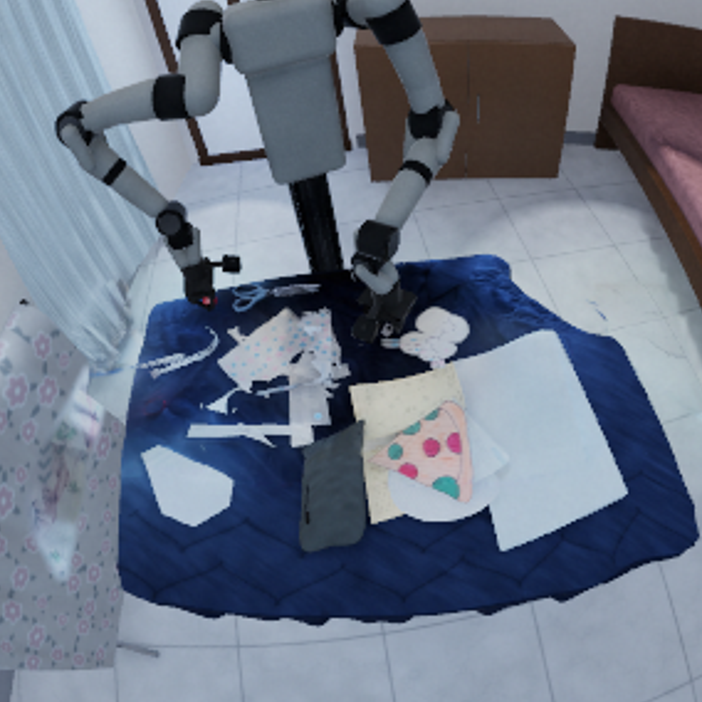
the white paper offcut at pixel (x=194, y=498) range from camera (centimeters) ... 87.6
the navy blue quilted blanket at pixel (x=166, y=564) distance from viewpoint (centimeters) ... 80.4
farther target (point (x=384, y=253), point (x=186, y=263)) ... point (x=186, y=263)
